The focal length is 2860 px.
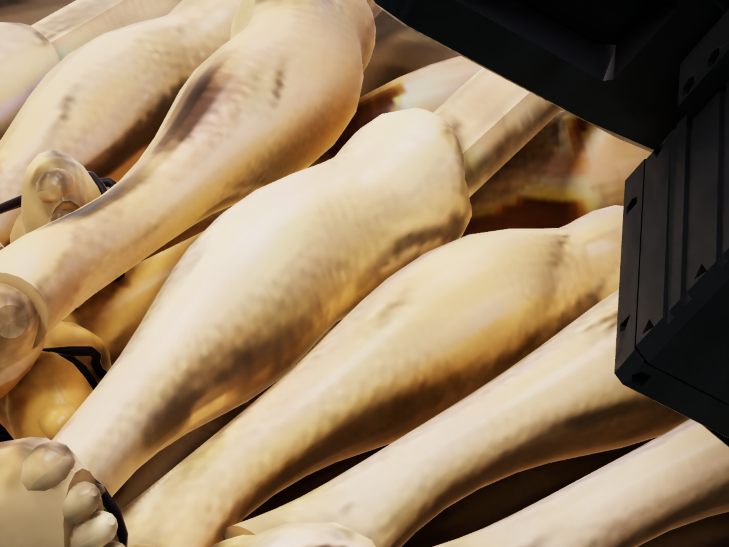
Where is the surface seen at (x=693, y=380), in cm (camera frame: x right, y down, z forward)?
(4.3, 1.4, 37.6)

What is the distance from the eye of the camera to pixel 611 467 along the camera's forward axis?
56.1cm

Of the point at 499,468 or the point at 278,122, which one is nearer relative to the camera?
the point at 499,468

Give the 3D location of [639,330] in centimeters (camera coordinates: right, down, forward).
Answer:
(3.6, 0.8, 37.7)

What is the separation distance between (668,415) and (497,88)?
0.089 metres

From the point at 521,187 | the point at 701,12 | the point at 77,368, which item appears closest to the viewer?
the point at 701,12

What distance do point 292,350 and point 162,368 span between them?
3.4cm

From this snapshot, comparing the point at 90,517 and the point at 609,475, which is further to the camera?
the point at 609,475

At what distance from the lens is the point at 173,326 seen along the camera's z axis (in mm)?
580

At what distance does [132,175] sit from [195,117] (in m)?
0.022

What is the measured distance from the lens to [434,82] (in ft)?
2.248

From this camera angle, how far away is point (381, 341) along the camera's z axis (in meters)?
0.590

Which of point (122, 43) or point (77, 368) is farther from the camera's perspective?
point (122, 43)

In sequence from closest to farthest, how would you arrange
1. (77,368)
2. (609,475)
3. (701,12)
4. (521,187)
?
(701,12) < (609,475) < (77,368) < (521,187)

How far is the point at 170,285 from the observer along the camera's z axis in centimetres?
59.0

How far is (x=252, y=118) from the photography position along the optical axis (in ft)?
2.055

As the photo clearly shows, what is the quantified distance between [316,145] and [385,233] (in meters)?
0.045

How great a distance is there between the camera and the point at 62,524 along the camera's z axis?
0.493 m

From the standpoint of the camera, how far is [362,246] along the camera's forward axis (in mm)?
606

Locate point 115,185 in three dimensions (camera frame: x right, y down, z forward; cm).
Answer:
(-5.3, -1.9, 60.7)

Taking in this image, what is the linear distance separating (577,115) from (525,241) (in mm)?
204

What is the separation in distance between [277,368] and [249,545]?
5.2 cm

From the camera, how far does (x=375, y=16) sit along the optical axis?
2.332 ft
